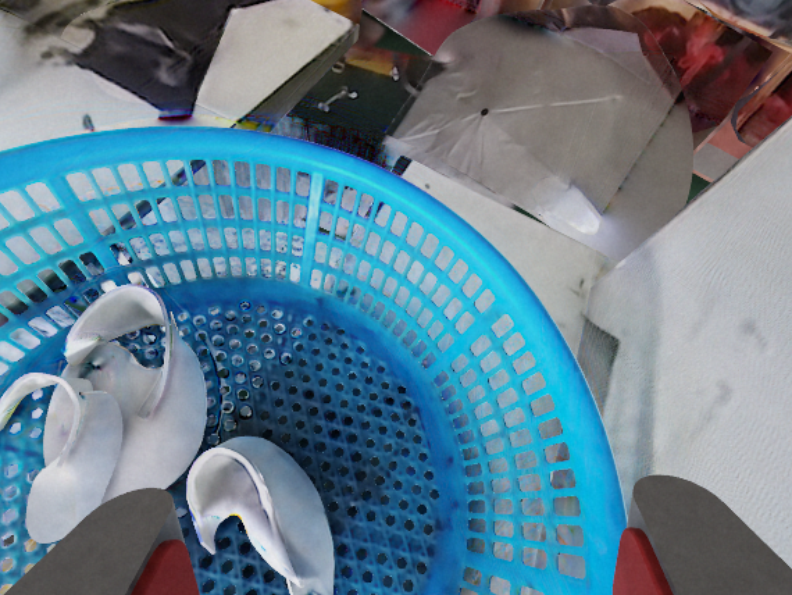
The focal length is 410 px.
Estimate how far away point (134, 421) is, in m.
0.33
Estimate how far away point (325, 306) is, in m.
0.42
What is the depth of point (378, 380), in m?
0.40
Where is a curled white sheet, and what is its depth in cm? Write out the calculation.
Location: (267, 496)
Endpoints: (195, 461), (334, 569)
Size in the image = √((334 - 195)² + (569 - 461)²) = 176 px
True size ≈ 13.0 cm
Depth = focal length × true size / size in the image = 410 × 13.0 / 176 = 30.3 cm
